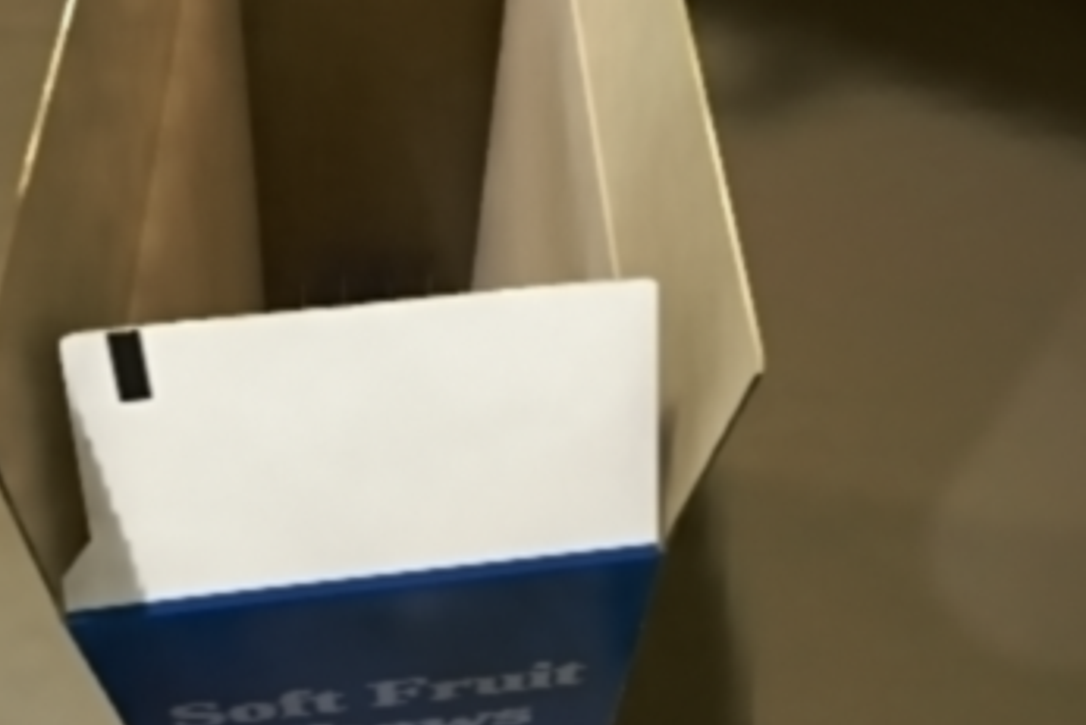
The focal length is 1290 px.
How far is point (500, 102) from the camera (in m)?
0.276
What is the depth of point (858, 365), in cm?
41.5
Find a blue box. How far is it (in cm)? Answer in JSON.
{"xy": [371, 622], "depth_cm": 12.5}
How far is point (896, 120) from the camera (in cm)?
48.4
